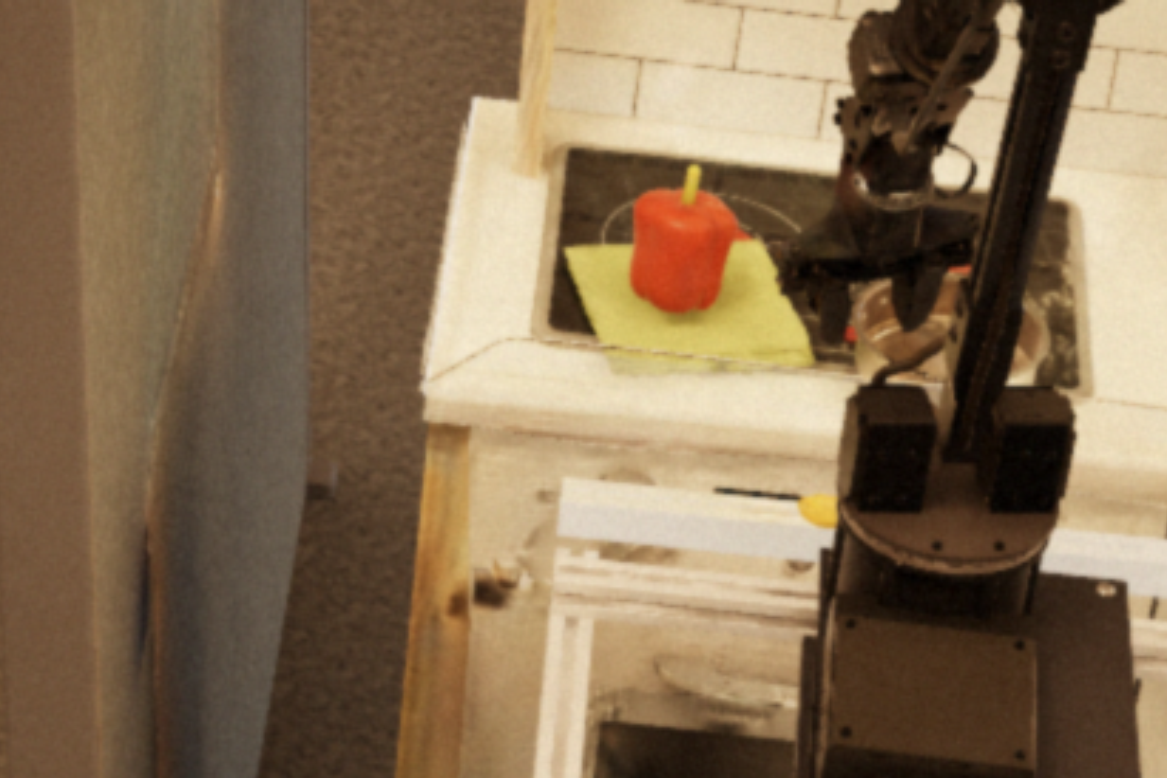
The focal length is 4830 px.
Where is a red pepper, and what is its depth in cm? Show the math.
Position in the image: (694, 254)
Opposite edges: (677, 314), (690, 165)
Apparent span = √((690 − 677)² + (314 − 165)²) = 150 px
Actual span ≈ 7.4 cm
Distance from the camera = focal length × actual span ÷ apparent span = 4830 × 7.4 ÷ 150 = 238.3 cm
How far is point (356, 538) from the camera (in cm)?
339.6
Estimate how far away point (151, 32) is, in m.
2.366
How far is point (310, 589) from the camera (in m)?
3.340
